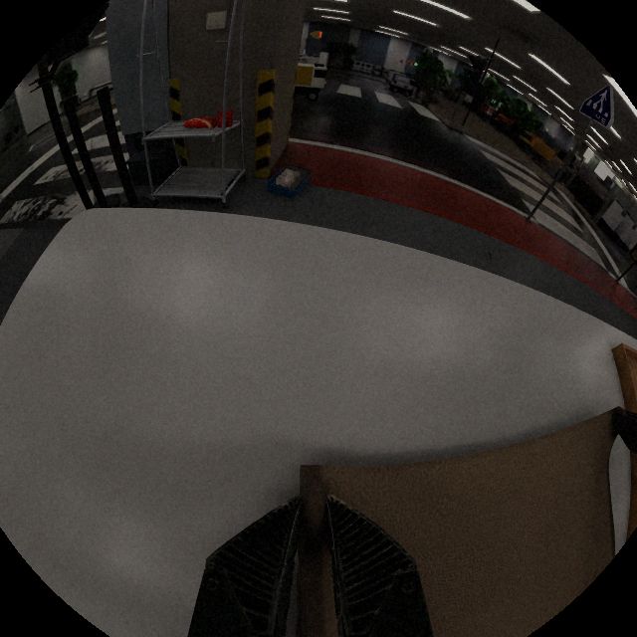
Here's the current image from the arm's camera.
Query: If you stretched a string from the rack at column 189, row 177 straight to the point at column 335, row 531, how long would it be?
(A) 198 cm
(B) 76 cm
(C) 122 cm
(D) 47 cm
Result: (A)
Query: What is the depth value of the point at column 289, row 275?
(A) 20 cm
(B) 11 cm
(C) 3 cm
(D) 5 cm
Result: (A)
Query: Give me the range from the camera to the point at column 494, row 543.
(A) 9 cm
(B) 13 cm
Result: (A)
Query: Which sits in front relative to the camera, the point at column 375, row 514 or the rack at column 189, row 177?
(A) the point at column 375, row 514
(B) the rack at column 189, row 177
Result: (A)
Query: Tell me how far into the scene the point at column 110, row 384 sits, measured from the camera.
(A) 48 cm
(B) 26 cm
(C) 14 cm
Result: (C)
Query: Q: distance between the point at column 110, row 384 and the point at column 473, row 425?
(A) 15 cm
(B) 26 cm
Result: (B)
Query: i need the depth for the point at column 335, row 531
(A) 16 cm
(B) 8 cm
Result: (B)
